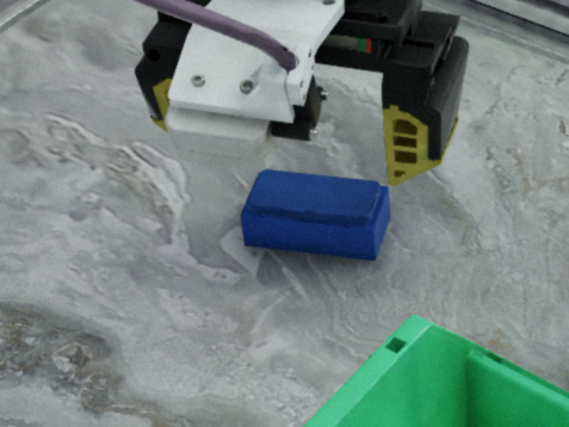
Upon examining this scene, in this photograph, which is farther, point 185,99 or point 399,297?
point 399,297

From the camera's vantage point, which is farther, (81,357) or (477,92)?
(477,92)

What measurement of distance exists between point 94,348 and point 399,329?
0.176 m

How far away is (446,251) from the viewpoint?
82.3 centimetres

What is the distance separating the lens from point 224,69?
701mm

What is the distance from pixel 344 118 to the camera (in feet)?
2.968

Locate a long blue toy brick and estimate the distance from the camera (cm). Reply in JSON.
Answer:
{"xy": [328, 224], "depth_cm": 81.4}

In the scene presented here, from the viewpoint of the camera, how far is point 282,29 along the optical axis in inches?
27.81

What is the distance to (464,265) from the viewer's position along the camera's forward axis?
2.671 feet

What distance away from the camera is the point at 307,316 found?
798 millimetres

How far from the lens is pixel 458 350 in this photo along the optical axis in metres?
0.699

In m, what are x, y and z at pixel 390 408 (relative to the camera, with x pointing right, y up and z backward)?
(0.040, -0.074, -0.672)

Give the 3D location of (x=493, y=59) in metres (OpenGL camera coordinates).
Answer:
(0.110, 0.081, -0.932)

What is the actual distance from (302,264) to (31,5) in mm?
353

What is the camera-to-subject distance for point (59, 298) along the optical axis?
0.822 m

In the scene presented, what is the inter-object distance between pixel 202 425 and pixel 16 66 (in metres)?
0.292

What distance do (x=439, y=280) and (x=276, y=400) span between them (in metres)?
0.100

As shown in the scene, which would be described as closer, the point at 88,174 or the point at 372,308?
the point at 372,308
